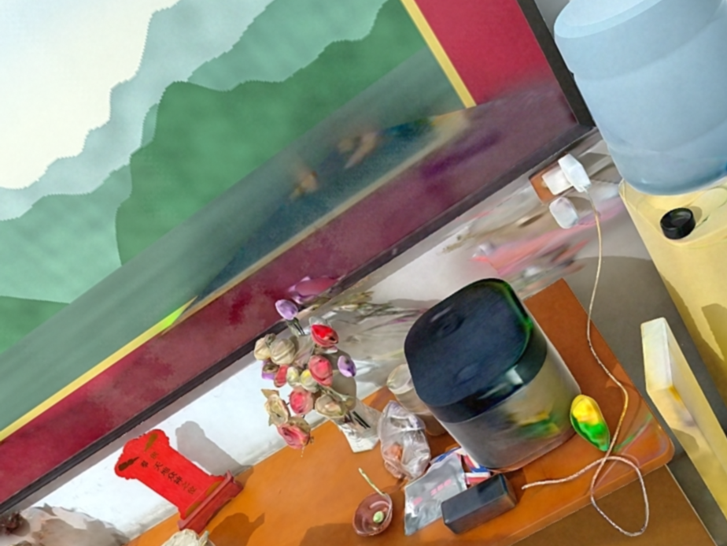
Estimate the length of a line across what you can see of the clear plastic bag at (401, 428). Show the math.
Actual size ≈ 17.3 cm
Edges: (396, 401), (411, 480)
Size in pixels = √((411 - 396)² + (480 - 401)²) = 80 px
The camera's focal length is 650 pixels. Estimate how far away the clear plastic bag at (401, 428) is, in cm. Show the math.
Distance from the camera = focal length × actual size / size in pixels = 650 × 17.3 / 80 = 140.6 cm
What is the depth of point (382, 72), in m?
1.219
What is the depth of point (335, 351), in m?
1.320
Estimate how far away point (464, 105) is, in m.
1.272
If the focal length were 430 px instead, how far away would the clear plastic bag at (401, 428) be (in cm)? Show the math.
Distance from the camera = focal length × actual size / size in pixels = 430 × 17.3 / 80 = 93.0 cm
